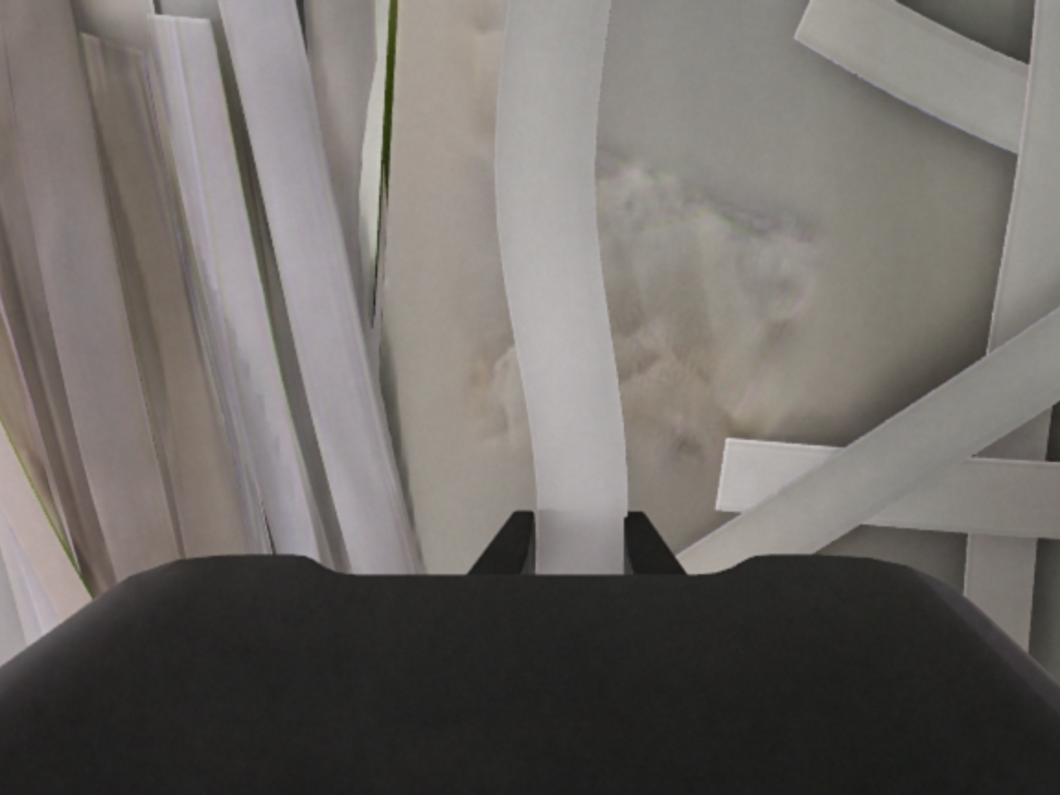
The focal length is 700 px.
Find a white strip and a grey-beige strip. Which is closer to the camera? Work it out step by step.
White strip: at (580, 521), depth ≈ 13.8 cm
Grey-beige strip: at (120, 105), depth ≈ 17.9 cm
Compare the depths: 13.8 < 17.9
Answer: white strip
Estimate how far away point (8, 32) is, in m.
0.177
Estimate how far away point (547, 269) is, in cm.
13.2
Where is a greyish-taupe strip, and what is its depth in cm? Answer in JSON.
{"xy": [41, 105], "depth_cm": 17.8}
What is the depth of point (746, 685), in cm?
2.2
